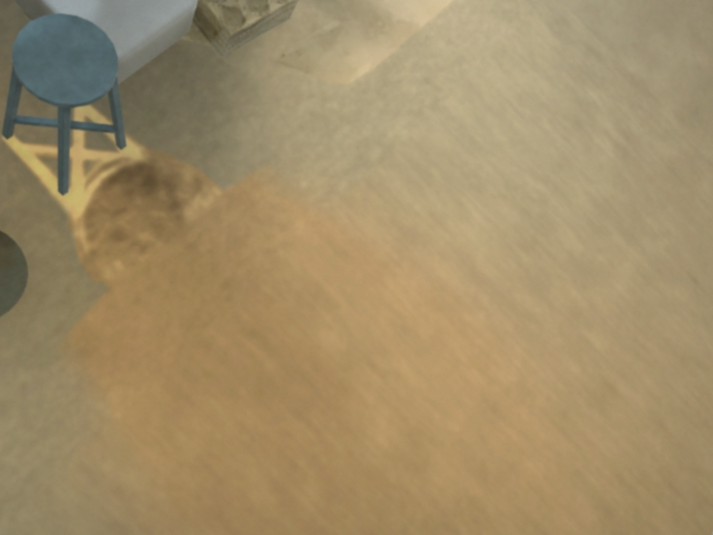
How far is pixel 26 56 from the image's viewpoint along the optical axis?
2060mm

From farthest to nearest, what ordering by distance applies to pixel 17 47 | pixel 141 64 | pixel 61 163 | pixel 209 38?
pixel 209 38 → pixel 141 64 → pixel 61 163 → pixel 17 47

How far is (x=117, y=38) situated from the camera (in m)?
2.518

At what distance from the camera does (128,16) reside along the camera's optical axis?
255.5cm

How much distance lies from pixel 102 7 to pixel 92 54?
49.5 centimetres

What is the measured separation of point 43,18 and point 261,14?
95.8cm

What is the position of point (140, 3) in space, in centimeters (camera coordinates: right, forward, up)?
(-77.7, 258.8, 95.3)

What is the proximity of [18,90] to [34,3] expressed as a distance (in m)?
0.474

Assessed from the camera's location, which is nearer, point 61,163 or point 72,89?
point 72,89

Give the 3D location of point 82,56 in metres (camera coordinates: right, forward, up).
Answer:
(-0.815, 2.124, 0.629)

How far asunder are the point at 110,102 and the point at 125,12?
41.8 cm

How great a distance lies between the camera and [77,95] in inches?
82.17

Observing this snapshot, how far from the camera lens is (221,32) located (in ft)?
9.249

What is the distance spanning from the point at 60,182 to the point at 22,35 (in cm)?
56.4

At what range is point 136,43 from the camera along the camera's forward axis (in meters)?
2.544

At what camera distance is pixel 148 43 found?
8.527 ft

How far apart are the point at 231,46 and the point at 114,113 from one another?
0.681m

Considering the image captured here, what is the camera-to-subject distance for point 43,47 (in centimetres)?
208.6

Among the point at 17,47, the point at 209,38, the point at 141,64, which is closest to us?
the point at 17,47

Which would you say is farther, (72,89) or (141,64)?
(141,64)

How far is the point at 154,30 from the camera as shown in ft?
8.470

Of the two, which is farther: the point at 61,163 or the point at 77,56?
the point at 61,163

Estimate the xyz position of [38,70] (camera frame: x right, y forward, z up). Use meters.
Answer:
(-0.924, 2.063, 0.575)
